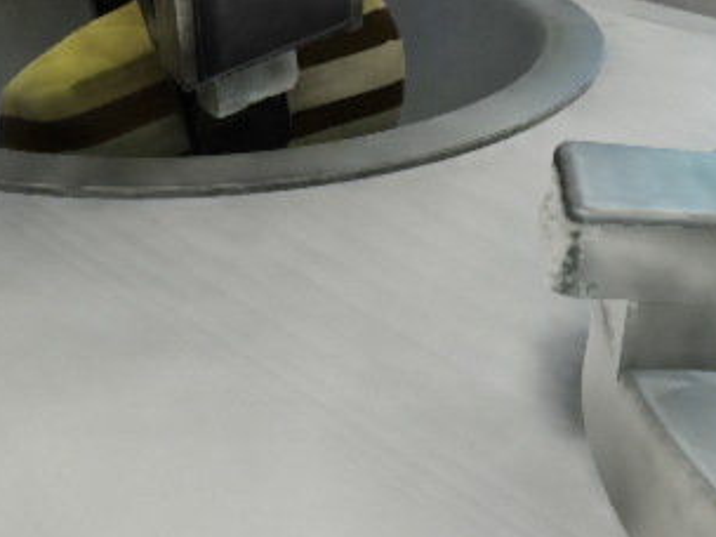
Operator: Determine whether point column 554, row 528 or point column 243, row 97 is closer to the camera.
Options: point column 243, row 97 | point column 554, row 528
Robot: point column 554, row 528
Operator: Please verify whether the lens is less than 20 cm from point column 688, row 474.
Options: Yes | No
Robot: Yes
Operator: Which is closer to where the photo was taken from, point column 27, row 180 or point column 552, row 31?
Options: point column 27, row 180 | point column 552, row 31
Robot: point column 27, row 180
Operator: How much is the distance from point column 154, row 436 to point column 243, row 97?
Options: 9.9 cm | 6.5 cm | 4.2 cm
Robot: 9.9 cm
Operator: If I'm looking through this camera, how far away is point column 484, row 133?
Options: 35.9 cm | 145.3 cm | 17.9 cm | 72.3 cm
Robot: 17.9 cm
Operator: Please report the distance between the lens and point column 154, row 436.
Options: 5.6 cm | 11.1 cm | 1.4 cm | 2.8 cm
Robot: 11.1 cm
